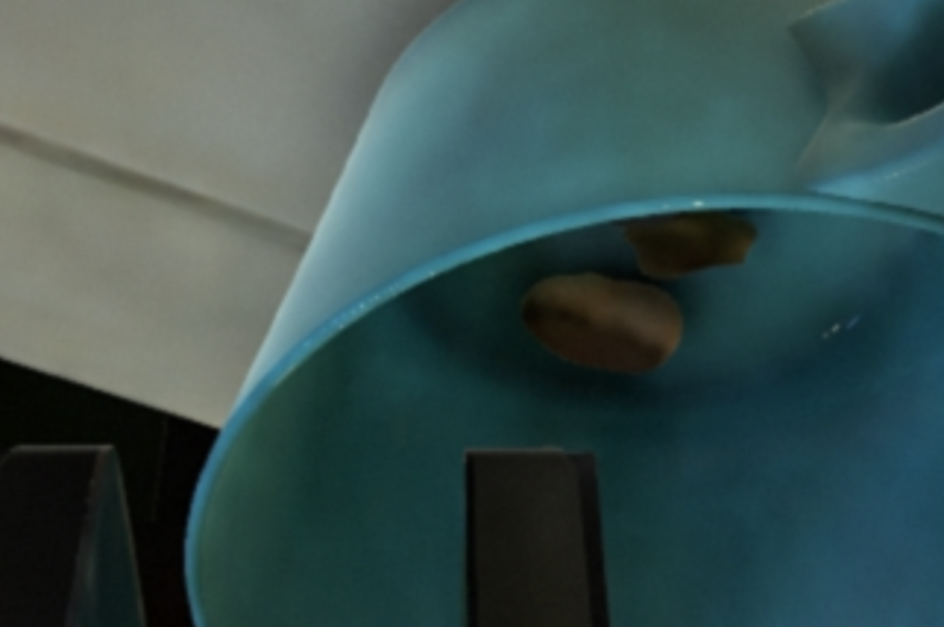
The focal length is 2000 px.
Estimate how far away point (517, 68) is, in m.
0.19
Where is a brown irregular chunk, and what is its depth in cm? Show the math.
Location: (699, 235)
Edges: (636, 255), (755, 229)
Size in the image = √((755 - 636)² + (255 - 229)²) = 122 px
Real size ≈ 1.4 cm
Depth = focal length · real size / size in the image = 2000 · 1.4 / 122 = 23.0 cm
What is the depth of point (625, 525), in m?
0.24
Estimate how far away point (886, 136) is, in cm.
16.3
